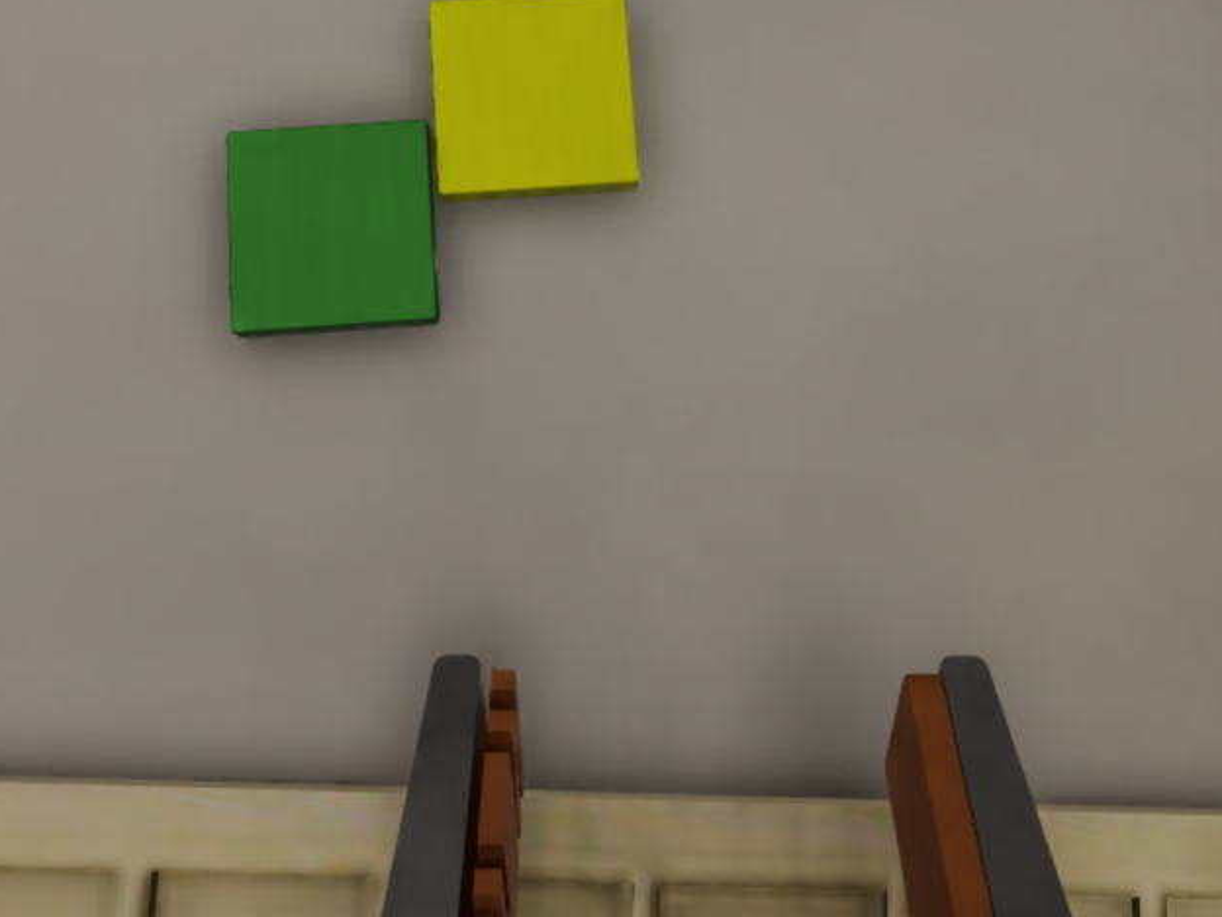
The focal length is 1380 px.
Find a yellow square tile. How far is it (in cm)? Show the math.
Position in the image: (519, 110)
Edges: (433, 102), (632, 89)
Apparent size = sqrt((632 - 433)**2 + (102 - 89)**2) = 199 px
True size ~ 2.5 cm
Depth = focal length * true size / apparent size = 1380 * 2.5 / 199 = 17.3 cm
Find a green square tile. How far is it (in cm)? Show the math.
Position in the image: (318, 271)
Edges: (324, 125), (337, 331)
Apparent size = sqrt((337 - 324)**2 + (331 - 125)**2) = 206 px
True size ~ 2.6 cm
Depth = focal length * true size / apparent size = 1380 * 2.6 / 206 = 17.4 cm
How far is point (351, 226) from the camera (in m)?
0.167
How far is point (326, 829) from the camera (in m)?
0.154
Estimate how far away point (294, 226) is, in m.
0.167
